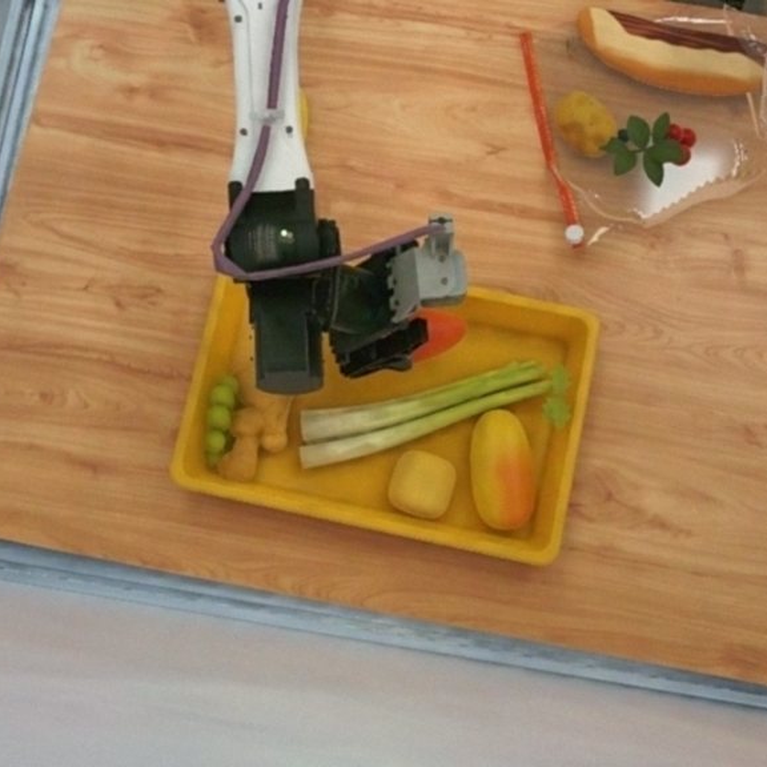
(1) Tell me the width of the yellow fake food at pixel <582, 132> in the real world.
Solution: 6.7cm.
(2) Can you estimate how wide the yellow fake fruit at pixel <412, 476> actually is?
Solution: 6.0cm.
